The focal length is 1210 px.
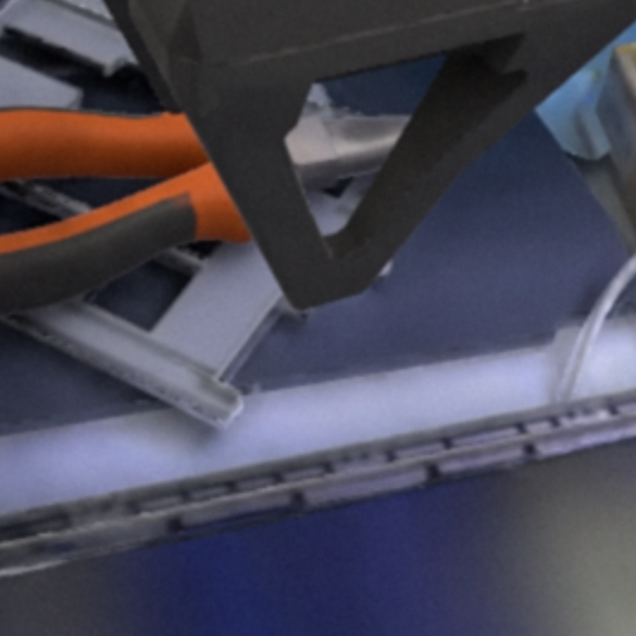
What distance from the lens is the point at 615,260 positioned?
320 mm

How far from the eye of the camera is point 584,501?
0.255 m

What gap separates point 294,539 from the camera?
0.246 meters

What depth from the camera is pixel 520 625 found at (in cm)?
23.4

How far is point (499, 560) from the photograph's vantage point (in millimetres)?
244

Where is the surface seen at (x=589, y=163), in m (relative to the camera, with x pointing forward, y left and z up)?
(0.358, -0.079, 0.045)

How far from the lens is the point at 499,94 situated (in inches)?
6.85

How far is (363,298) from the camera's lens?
306 mm

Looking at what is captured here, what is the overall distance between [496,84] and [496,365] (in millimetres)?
134

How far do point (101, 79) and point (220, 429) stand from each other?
0.136 metres

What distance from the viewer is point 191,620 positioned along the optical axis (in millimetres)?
232

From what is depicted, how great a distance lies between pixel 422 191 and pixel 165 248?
0.113 meters

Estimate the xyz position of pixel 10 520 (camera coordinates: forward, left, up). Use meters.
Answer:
(0.247, 0.064, -0.042)
